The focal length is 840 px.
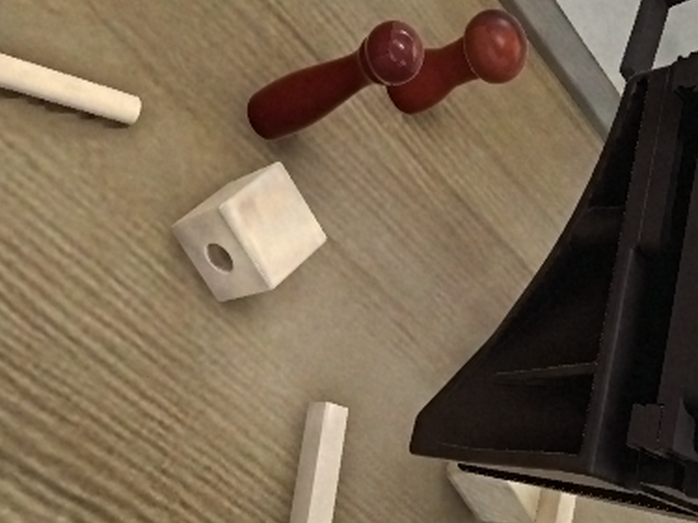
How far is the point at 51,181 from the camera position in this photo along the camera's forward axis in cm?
24.0

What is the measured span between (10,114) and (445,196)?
0.598ft

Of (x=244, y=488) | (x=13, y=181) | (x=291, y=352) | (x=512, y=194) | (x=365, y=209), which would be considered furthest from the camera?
(x=512, y=194)

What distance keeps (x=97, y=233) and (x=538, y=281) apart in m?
0.127

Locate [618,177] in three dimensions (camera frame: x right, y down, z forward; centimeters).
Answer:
(6.7, -2.1, 21.2)

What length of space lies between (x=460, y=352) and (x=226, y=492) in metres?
0.125

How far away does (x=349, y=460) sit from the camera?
29.7 cm

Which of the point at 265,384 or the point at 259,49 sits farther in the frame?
the point at 259,49

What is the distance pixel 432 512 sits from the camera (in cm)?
32.1

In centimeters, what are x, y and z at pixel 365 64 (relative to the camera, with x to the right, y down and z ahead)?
(0.5, -5.8, 25.0)

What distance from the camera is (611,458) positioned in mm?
181

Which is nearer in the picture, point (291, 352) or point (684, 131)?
point (684, 131)

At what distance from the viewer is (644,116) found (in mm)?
201

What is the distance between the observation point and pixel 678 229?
19.2cm

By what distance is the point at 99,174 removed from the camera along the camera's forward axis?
0.822 ft

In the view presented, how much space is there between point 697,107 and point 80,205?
0.166 metres

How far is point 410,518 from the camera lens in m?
0.313
